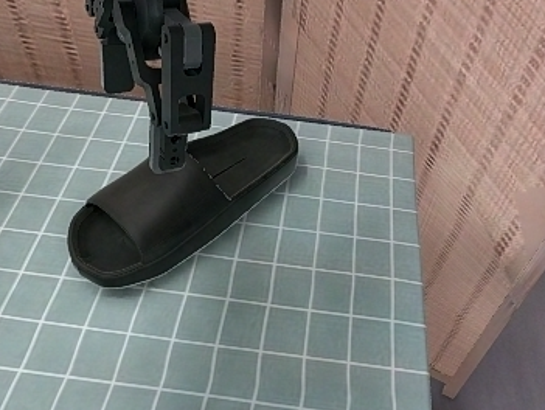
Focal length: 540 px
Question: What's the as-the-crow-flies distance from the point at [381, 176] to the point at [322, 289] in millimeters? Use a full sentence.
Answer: The 3D distance between the point at [381, 176] and the point at [322, 289] comes to 175mm.

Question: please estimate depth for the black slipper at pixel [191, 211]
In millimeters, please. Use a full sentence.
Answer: From the lens, the black slipper at pixel [191, 211] is about 496mm away.

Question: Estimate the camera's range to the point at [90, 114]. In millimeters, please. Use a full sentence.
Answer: The estimated depth of the point at [90, 114] from the camera is 656mm.

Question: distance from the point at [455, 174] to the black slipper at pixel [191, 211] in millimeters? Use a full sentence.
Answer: The distance separating the point at [455, 174] and the black slipper at pixel [191, 211] is roughly 480mm.

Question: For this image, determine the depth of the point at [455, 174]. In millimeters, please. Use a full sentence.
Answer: Measured from the camera, the point at [455, 174] is 816mm away.

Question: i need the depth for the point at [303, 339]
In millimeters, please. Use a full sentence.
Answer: Along the camera's viewing axis, the point at [303, 339] is 467mm out.

